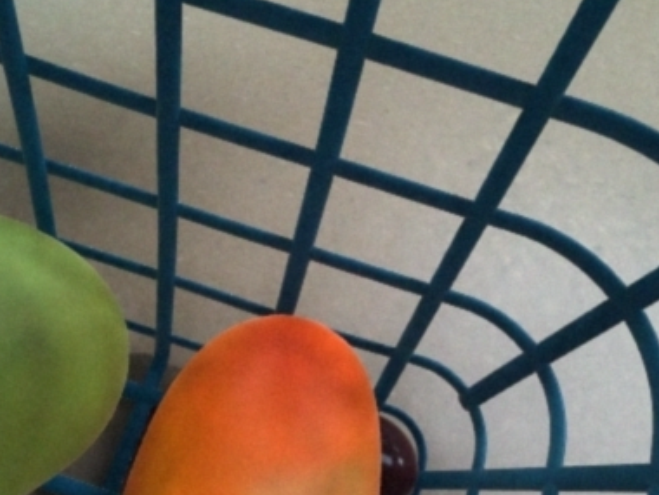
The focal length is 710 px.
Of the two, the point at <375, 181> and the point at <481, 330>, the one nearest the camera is the point at <375, 181>.
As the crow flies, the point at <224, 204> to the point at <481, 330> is 9.1cm.
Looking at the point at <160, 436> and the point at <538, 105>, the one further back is the point at <160, 436>.
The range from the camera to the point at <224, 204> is 23.1cm.
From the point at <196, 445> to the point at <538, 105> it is 9.5cm.
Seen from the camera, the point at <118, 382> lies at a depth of 16.4cm.
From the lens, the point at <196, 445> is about 14.8cm away.
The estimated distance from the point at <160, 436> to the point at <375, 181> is 7.6cm.
